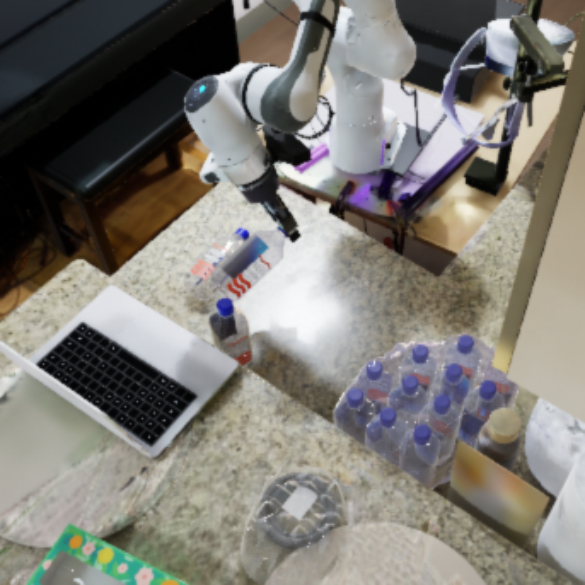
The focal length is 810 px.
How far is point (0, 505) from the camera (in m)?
1.270
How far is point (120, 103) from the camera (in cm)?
265.4
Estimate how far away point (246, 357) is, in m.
1.546
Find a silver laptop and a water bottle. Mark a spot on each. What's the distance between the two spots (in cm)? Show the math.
Silver laptop: at (84, 362), depth ~ 142.3 cm
Water bottle: at (244, 260), depth ~ 151.1 cm
Offset in the image plane ~ 32.3 cm
Depth offset = 151.1 - 142.3 = 8.8 cm
Straight-line distance = sqrt(offset in the image plane**2 + depth offset**2) = sqrt(32.3**2 + 8.8**2) = 33.5 cm
